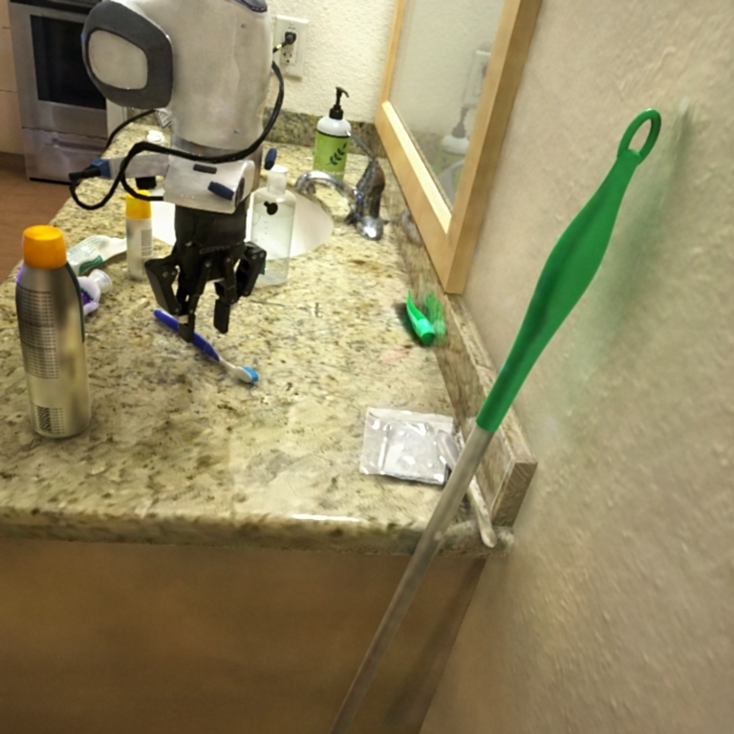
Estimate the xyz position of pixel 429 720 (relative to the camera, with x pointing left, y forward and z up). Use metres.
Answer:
(-0.077, 0.819, -0.435)

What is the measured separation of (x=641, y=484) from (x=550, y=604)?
16.0 cm

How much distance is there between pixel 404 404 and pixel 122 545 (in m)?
0.327

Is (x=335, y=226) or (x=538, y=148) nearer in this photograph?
(x=538, y=148)

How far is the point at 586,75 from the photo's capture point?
0.553 metres

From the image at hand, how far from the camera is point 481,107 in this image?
753 mm

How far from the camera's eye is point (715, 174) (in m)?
0.383

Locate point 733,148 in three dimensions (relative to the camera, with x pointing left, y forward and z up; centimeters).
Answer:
(-20.4, 37.0, 12.1)

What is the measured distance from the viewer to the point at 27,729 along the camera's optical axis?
30.25 inches

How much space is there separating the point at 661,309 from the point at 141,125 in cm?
136.1

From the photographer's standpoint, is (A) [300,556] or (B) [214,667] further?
(B) [214,667]

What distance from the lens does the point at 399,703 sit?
81.4cm

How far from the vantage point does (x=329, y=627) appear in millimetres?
716

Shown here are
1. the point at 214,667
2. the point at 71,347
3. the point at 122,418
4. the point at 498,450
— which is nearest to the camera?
the point at 71,347

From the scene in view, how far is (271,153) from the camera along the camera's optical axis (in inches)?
26.01

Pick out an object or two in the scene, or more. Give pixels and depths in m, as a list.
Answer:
- flat plastic packet (409,439): 0.694 m
- green tapered container (418,323): 0.884 m
- grey spray can (36,305): 0.541 m
- metal tap (369,215): 1.175 m
- toothbrush (203,346): 0.769 m
- white sunscreen bottle (143,252): 0.874 m

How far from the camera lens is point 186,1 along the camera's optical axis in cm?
55.3

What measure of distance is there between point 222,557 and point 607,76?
53.7cm
